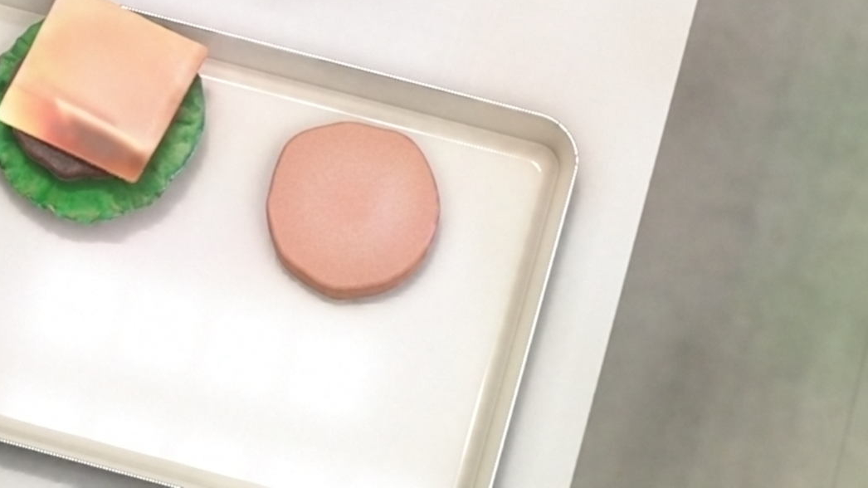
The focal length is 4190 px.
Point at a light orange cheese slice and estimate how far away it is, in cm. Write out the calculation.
Position in the image: (96, 93)
Endpoints: (30, 48), (172, 117)
Apparent size = sqrt((172 - 30)^2 + (117 - 48)^2) = 158 px
True size: about 8.5 cm
Depth = focal length * true size / apparent size = 4190 * 8.5 / 158 = 225.4 cm
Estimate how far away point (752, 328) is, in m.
3.017
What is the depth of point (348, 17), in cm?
229.6
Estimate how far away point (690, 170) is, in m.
3.058
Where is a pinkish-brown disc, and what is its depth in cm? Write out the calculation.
Position in the image: (383, 216)
Endpoints: (332, 298), (372, 125)
Apparent size = sqrt((372 - 332)^2 + (298 - 125)^2) = 178 px
True size: about 9.7 cm
Depth = focal length * true size / apparent size = 4190 * 9.7 / 178 = 228.3 cm
